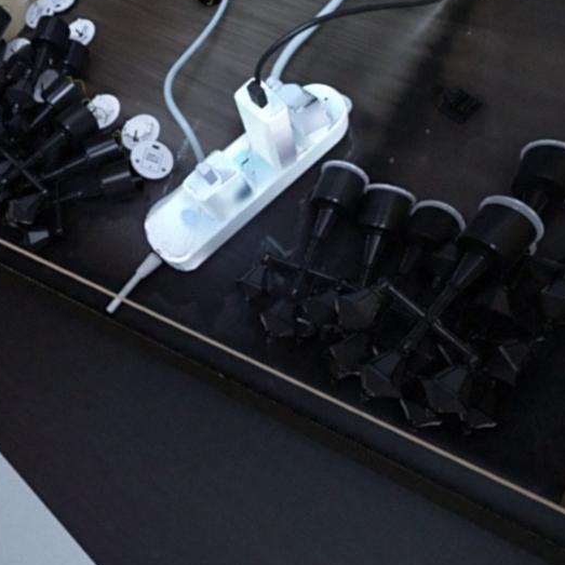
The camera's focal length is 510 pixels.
quick check: pixel (96, 77) or pixel (482, 278) closer to cam? Pixel (482, 278)
Range to the white power strip at pixel (193, 231) in cm? Roughly 40.0 centimeters
I'd like to know which is nearer the camera: pixel (24, 300) or pixel (129, 14). Pixel (24, 300)
For the log: distance between pixel (211, 140) and the white power strip at pixel (193, 231) in cm? Roughly 10.1 centimeters
i need the depth for pixel (212, 51)
Use cm. Roughly 47.4 centimeters
What's the camera's distance to pixel (211, 140) in cm? Roughly 45.0 centimeters
Camera distance of pixel (286, 91) in cm? Roughly 38.8 centimeters
Not the pixel distance, the real one: how far is pixel (286, 91) from pixel (129, 14) in cm? Roughly 24.8 centimeters
